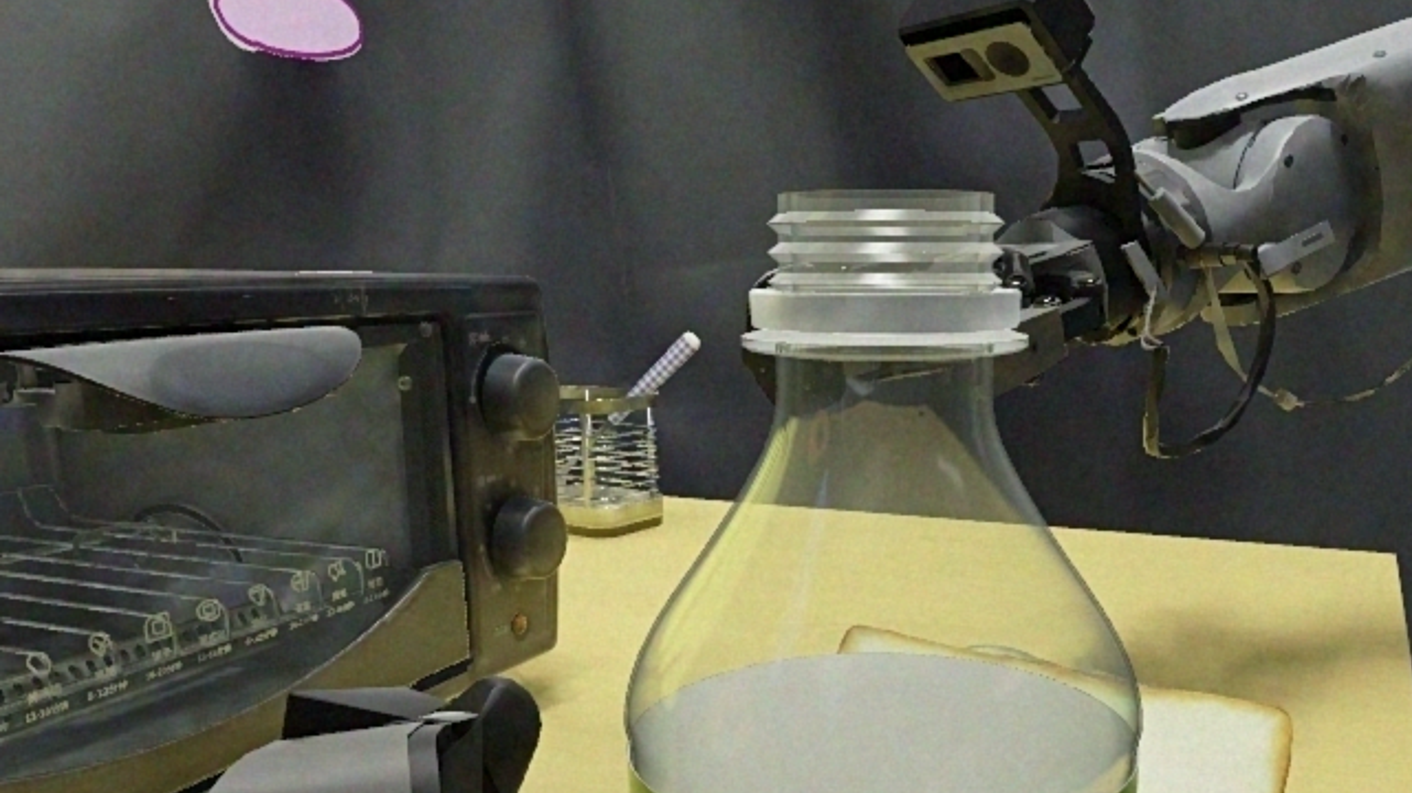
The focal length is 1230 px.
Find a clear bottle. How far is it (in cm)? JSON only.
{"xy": [822, 765], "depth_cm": 12.4}
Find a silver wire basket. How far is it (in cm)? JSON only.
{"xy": [609, 520], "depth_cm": 91.2}
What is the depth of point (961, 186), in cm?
136.0
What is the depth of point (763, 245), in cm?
147.8
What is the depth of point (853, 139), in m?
1.404
